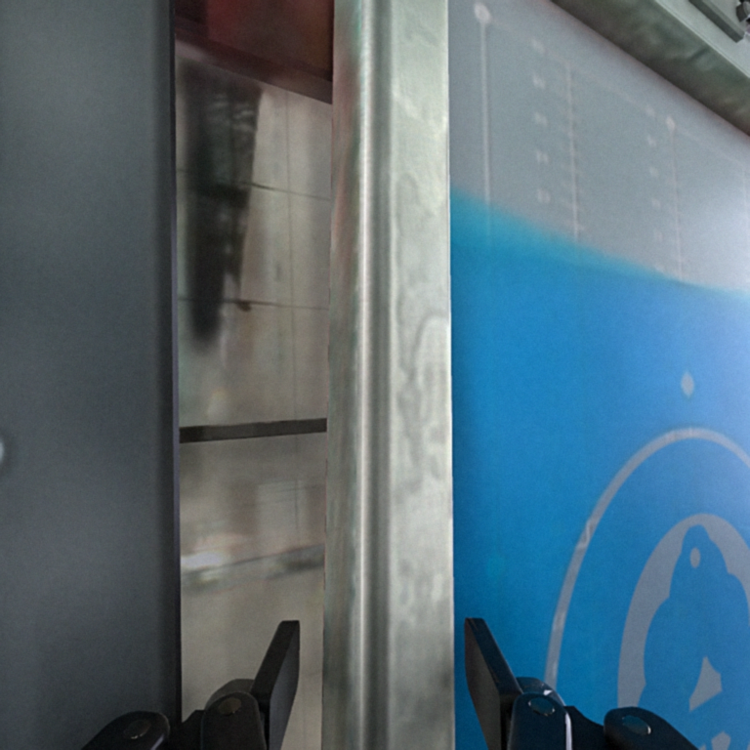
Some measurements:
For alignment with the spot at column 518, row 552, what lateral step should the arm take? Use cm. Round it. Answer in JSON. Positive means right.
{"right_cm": 6}
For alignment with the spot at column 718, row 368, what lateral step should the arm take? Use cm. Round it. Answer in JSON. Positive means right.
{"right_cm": 23}
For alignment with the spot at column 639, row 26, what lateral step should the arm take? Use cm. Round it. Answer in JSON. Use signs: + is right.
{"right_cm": 15}
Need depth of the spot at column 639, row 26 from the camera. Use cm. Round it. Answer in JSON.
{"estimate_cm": 22}
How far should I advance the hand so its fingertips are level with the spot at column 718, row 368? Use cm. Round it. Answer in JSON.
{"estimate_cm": 11}
